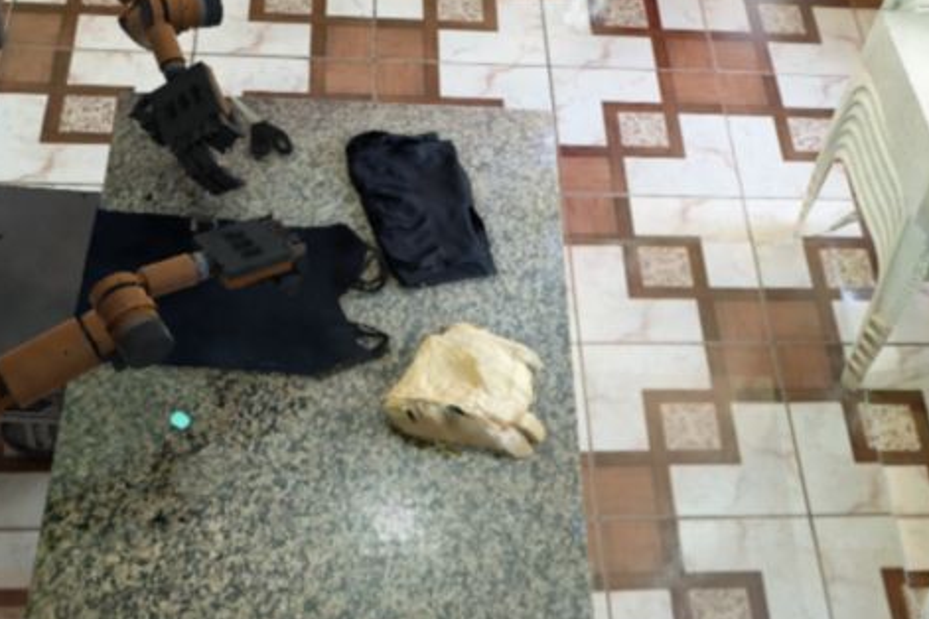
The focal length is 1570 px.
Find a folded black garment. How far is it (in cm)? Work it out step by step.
Location: (411, 235)
Edges: (369, 223), (471, 189)
Apparent size = sqrt((471 - 369)^2 + (223 - 189)^2) = 108 px
True size ≈ 21.8 cm
Distance = focal length * true size / apparent size = 1570 * 21.8 / 108 = 316.9 cm
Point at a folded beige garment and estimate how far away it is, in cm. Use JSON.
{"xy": [480, 367], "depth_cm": 274.7}
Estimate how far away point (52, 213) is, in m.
3.458
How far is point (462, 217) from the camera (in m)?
3.005
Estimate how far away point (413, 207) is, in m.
3.001
